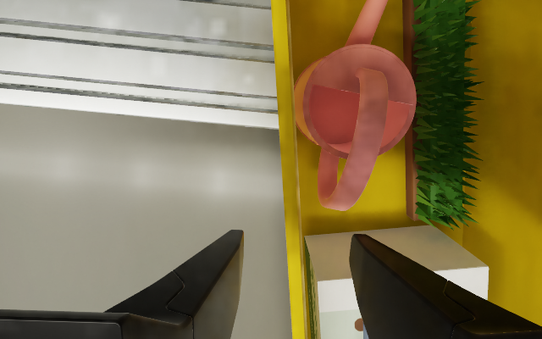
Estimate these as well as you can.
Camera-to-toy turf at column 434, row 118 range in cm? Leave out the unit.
19
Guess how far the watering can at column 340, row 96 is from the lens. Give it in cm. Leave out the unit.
21
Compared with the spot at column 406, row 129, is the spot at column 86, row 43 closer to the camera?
no
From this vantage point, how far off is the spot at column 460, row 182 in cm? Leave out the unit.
19
